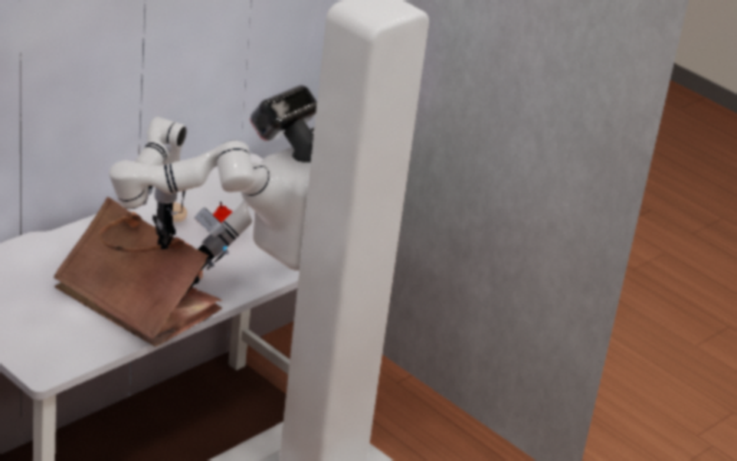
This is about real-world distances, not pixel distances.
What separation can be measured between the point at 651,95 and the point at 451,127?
76.4 centimetres

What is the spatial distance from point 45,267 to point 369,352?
36.07 inches

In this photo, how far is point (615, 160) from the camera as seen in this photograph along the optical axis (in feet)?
15.354

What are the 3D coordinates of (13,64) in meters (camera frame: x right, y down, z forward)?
(-0.912, -0.427, 4.388)

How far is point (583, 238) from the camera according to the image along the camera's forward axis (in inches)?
190.98

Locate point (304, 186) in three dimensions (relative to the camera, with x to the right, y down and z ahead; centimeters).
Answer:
(-15.4, -10.6, 411.7)

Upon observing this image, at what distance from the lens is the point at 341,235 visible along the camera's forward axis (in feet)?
13.312

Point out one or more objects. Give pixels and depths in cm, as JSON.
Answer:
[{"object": "brown handbag", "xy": [144, 296], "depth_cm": 435.2}]

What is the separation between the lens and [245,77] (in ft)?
16.525

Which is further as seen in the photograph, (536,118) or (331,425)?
(536,118)

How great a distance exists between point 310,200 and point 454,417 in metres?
1.523

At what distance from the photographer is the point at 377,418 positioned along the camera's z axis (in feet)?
17.590

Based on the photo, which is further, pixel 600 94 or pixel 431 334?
pixel 431 334

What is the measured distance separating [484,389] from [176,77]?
1398 mm

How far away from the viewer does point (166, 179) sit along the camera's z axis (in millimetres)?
4011

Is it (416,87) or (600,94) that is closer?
(416,87)

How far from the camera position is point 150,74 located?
474.8 centimetres

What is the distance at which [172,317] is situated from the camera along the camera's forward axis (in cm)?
438.8
